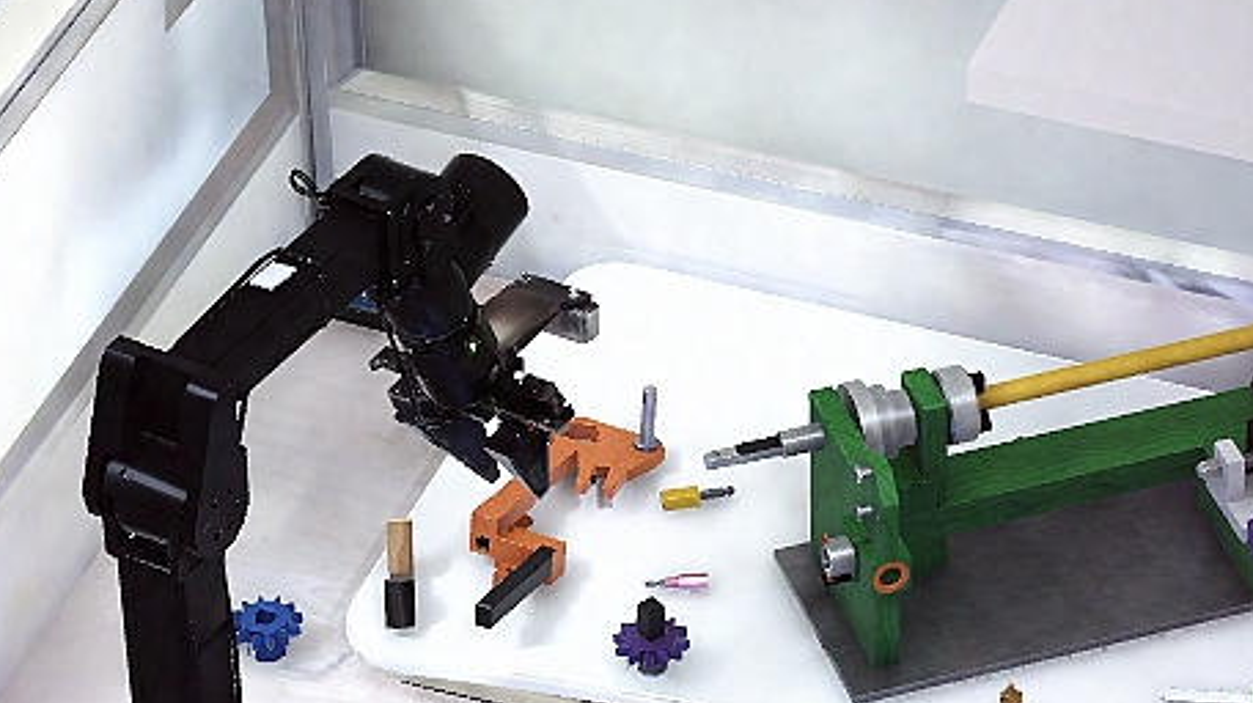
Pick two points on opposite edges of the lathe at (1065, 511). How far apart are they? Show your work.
Physical span ≈ 18.5 cm
Edge pixels: (1033, 375), (1098, 648)
Span in the image = √((1098 − 1033)² + (648 − 375)²) = 281 px
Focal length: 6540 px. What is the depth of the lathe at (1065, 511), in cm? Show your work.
Distance from the camera = focal length × physical span ÷ span in the image = 6540 × 18.5 ÷ 281 = 430.6 cm
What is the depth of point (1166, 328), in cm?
453.1
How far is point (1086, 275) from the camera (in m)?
4.531
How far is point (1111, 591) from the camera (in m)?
4.346
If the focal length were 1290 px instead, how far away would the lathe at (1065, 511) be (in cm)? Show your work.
Distance from the camera = focal length × physical span ÷ span in the image = 1290 × 18.5 ÷ 281 = 84.9 cm
